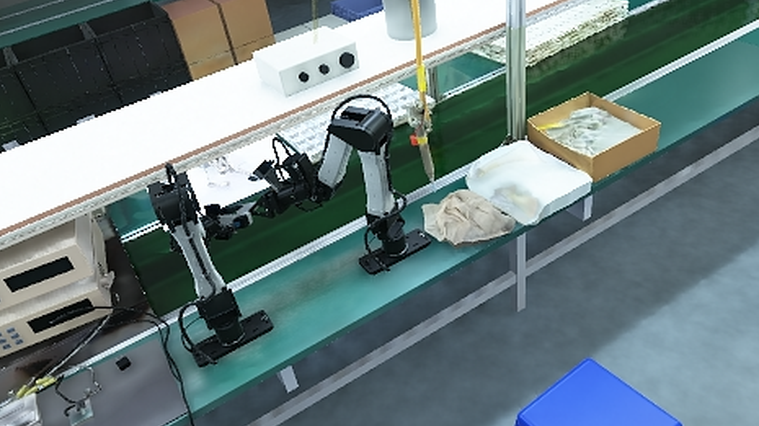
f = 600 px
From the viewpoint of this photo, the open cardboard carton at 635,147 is 1.8 metres away.
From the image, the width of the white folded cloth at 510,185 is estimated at 0.3 metres.
